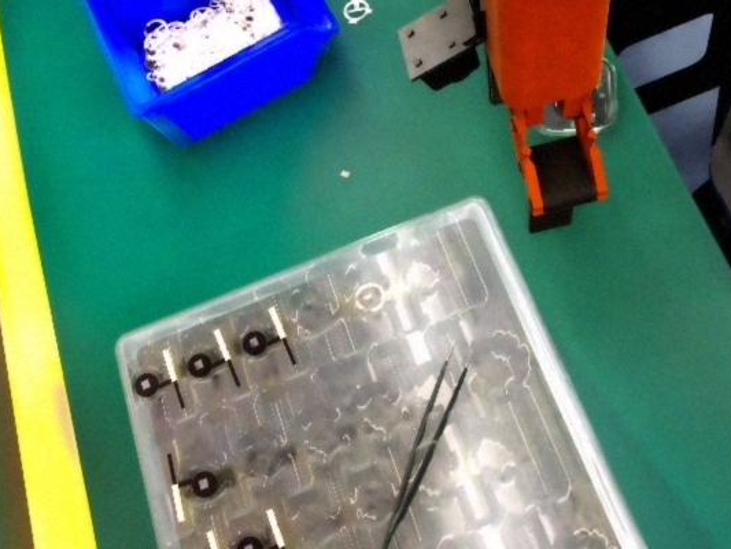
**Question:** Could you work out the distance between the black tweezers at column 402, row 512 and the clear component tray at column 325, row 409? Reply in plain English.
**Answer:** Best guess: 68 mm.

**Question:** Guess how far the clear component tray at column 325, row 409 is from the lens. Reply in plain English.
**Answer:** The depth is 468 mm.

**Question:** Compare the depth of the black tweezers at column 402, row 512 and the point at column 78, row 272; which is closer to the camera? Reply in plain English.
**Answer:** Pretty sure it's the black tweezers at column 402, row 512.

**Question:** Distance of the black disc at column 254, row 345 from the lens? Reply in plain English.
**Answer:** Around 491 mm.

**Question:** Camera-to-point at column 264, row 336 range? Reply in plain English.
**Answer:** Somewhere near 493 mm.

